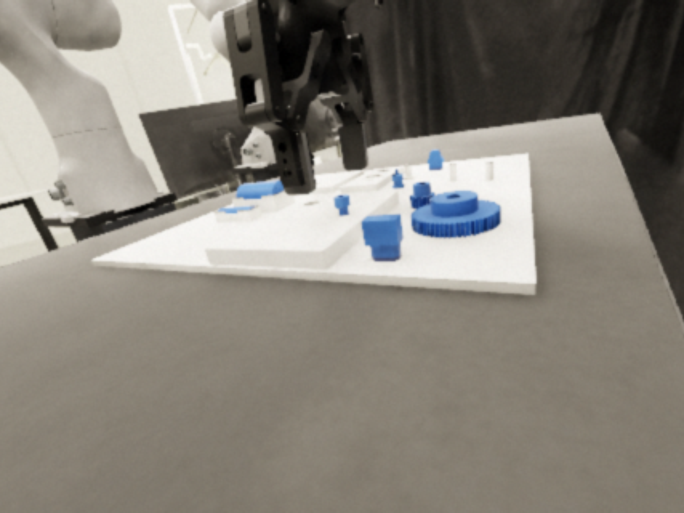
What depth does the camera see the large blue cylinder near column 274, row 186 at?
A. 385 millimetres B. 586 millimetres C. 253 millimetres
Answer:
A. 385 millimetres
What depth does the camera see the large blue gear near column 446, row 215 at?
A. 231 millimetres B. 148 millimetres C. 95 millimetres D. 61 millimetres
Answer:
A. 231 millimetres
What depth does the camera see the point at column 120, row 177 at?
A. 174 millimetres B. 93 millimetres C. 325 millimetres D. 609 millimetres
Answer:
D. 609 millimetres
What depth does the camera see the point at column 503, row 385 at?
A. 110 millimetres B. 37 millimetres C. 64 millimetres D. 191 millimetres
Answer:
A. 110 millimetres
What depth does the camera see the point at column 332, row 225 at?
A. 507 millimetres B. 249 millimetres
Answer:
B. 249 millimetres
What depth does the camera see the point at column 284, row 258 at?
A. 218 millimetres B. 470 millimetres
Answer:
A. 218 millimetres
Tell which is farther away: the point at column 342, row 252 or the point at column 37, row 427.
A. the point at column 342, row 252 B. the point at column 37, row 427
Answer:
A. the point at column 342, row 252
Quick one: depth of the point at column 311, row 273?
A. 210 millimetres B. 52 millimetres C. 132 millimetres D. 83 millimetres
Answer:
A. 210 millimetres
